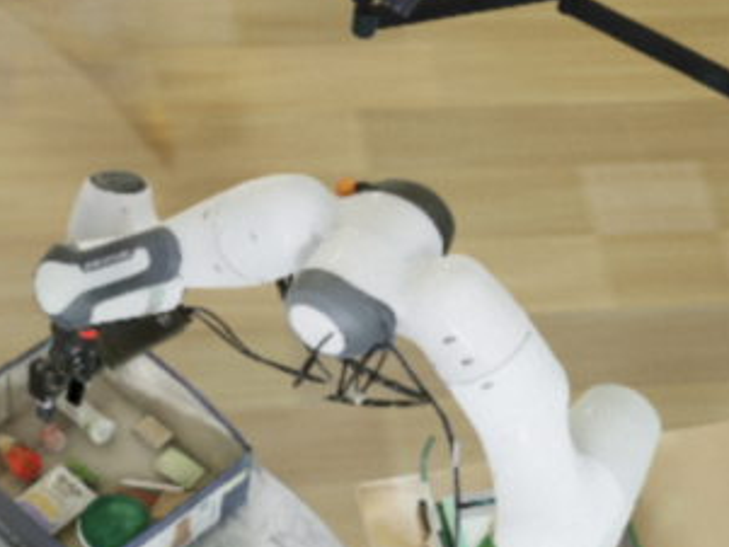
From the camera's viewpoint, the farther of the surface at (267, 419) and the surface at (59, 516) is the surface at (267, 419).
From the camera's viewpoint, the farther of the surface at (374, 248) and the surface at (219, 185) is the surface at (219, 185).
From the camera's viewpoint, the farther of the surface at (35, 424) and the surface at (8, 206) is the surface at (8, 206).
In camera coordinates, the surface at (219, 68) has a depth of 4.37 metres.
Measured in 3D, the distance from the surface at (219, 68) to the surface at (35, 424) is 1.59 metres.
